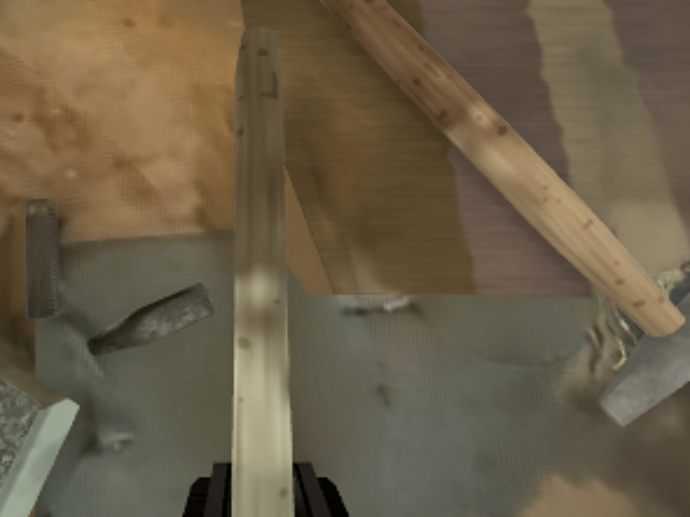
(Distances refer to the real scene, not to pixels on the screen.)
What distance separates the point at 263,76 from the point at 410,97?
0.13 metres

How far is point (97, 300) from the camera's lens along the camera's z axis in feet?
0.63

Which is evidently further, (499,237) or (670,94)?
(670,94)

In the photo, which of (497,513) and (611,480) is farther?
(611,480)

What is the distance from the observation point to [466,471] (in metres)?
0.24

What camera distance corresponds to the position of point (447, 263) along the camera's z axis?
0.26m

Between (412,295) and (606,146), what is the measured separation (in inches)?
6.48

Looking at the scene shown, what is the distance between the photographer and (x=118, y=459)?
0.18 metres

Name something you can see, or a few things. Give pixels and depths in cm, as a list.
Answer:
- hammer [394, 43]: 24.9 cm

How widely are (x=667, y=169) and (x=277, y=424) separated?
11.98 inches

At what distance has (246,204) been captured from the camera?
0.471ft

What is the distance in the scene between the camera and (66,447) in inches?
6.94

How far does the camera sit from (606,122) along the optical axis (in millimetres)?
304

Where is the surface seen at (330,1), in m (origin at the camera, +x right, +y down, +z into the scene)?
(-0.014, -0.167, 0.252)

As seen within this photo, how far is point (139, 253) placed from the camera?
205mm

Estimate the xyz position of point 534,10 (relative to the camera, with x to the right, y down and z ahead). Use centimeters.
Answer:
(12.1, -17.3, 30.8)

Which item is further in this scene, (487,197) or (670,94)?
(670,94)

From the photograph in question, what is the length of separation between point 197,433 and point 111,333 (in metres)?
0.07
